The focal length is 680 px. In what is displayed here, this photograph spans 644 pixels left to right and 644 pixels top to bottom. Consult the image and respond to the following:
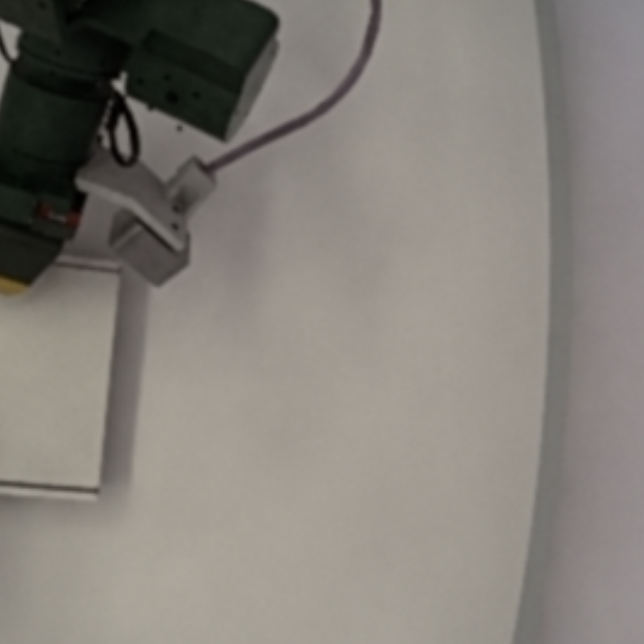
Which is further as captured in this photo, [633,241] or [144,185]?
[633,241]

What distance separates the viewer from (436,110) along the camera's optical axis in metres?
0.597

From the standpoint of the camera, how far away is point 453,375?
0.581 metres

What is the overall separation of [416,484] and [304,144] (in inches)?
11.44

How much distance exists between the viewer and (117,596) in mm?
444

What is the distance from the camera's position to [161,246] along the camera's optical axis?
354 millimetres

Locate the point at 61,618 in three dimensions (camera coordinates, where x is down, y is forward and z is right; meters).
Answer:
(0.210, 0.425, -0.179)

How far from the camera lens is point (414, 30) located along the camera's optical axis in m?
0.596

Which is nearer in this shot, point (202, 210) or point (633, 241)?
point (202, 210)

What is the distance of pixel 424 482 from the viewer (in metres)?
0.561

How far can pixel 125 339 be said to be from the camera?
46.1 centimetres

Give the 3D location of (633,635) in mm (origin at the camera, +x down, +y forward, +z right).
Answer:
(265, 525, 289)

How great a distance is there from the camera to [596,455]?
2.007 ft

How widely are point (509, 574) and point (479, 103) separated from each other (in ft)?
1.437

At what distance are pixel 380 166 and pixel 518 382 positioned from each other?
0.230 meters

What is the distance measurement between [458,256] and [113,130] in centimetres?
34.7
